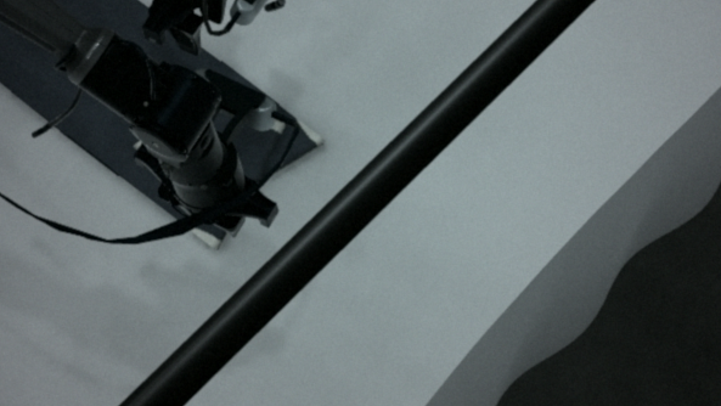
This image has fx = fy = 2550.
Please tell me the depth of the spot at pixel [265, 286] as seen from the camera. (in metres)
1.34
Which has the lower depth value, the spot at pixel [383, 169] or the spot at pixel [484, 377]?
spot at pixel [383, 169]
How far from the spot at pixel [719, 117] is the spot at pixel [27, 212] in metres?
0.81
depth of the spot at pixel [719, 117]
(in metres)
2.74
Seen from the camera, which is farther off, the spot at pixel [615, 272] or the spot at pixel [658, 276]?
spot at pixel [658, 276]
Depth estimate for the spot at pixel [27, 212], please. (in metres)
2.33
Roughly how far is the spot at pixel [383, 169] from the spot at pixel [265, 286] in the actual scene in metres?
0.10
